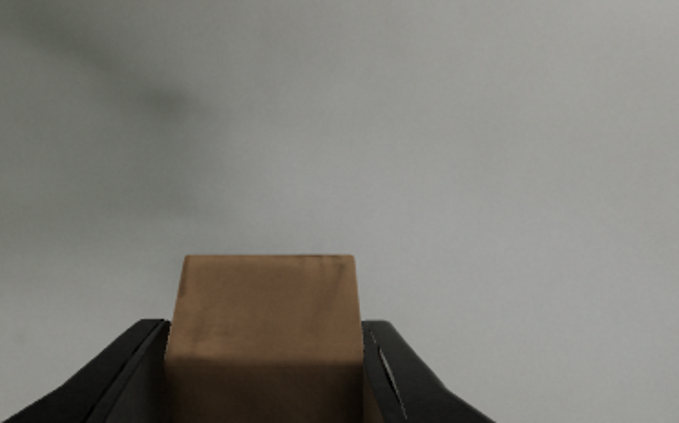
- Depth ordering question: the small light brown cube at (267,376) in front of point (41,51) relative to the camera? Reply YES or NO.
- YES
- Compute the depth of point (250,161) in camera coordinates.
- roughly 20.4 cm
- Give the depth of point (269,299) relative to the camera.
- roughly 14.1 cm
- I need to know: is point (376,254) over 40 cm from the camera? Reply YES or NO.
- NO
